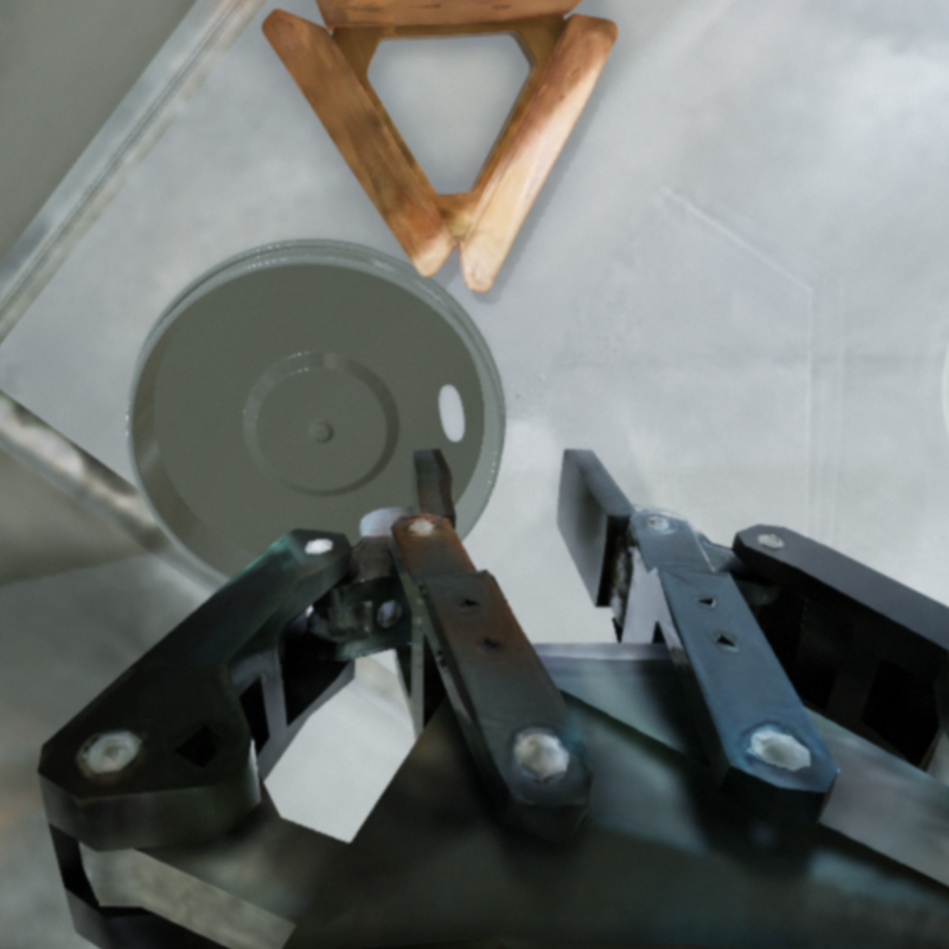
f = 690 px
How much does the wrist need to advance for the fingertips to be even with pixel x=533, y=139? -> That'd be 3.7 cm.
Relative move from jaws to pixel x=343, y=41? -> 3.6 cm left, 10.4 cm up and 3.9 cm forward to get there.
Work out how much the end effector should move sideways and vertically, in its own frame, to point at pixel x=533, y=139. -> The alignment correction needed for pixel x=533, y=139 in the tool frame is 1.2 cm right and 8.2 cm up.
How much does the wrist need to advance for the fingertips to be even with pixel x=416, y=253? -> It's 3.7 cm.
